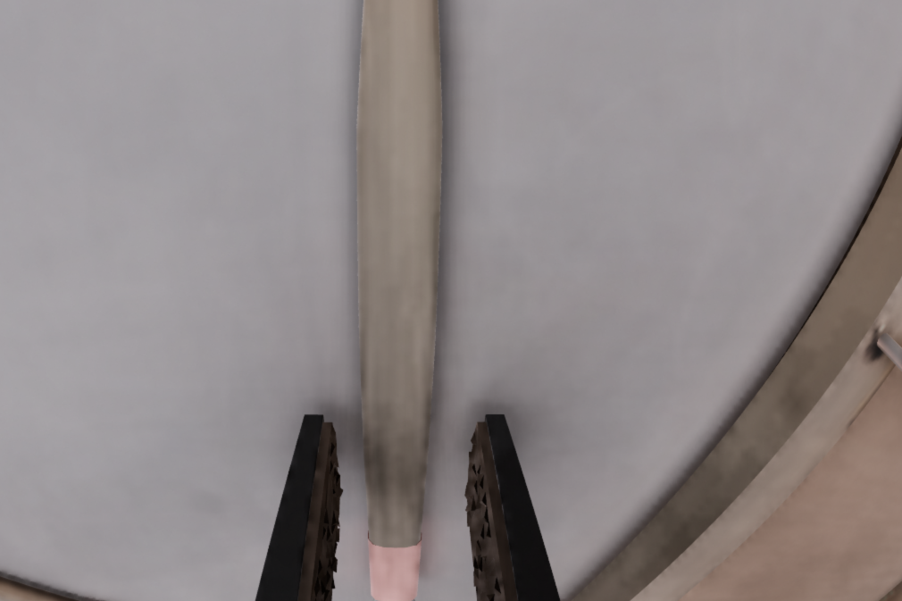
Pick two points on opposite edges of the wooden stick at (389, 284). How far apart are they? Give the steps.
Actual span: about 1.4 cm
Opposite edges: (358, 284), (437, 284)
Apparent span = 437 - 358 = 79 px
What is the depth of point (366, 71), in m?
0.071
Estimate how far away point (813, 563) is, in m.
0.172
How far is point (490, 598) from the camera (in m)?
0.085
